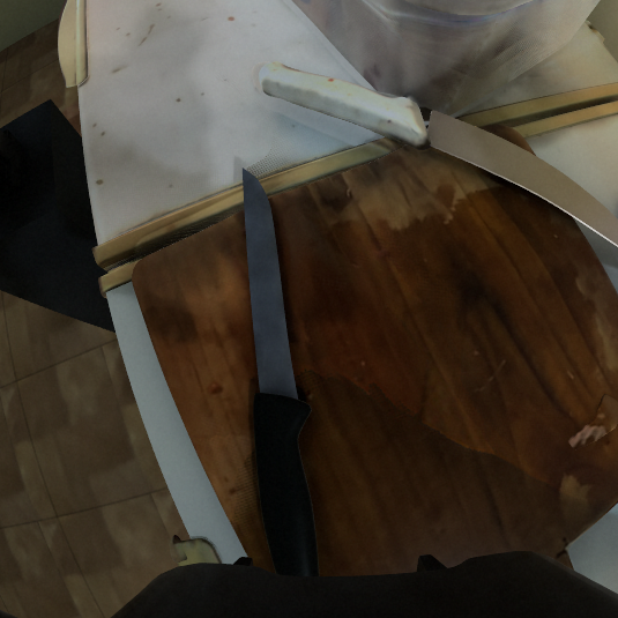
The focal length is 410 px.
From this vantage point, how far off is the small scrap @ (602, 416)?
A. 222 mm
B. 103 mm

A.

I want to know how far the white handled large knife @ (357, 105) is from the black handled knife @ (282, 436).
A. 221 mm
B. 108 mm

A.

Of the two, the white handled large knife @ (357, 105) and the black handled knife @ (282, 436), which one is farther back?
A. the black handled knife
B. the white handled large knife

B.

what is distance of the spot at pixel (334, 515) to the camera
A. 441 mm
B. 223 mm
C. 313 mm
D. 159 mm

B.

